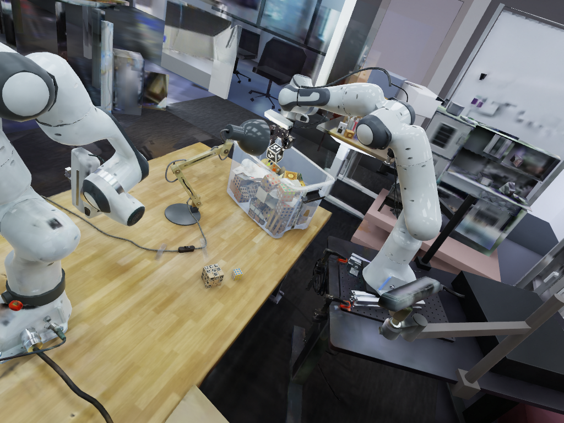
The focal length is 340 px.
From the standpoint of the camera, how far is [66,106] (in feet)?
2.10

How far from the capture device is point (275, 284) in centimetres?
127.7

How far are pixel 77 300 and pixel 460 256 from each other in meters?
2.63

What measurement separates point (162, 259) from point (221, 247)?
0.781 feet

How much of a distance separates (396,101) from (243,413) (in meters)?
1.50

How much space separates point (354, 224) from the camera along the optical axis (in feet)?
10.59

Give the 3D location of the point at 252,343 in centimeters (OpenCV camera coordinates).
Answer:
(-16.5, 73.9, 187.8)

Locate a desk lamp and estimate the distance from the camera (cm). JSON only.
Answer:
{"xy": [245, 135], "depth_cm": 131.0}

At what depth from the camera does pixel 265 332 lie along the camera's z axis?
6.434 feet

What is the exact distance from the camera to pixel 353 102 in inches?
43.43

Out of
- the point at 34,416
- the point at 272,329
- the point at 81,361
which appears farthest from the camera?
the point at 272,329

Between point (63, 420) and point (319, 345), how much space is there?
3.298 ft

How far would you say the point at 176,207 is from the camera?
1454 millimetres

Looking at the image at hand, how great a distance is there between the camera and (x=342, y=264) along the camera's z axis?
142.2 cm

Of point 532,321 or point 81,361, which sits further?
point 532,321

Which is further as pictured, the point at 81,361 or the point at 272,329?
the point at 272,329

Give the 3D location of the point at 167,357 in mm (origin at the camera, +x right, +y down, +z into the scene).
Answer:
(-318, 405, 933)

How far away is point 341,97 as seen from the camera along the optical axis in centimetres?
113.8

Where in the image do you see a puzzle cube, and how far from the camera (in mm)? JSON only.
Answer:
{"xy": [216, 276], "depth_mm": 1145}
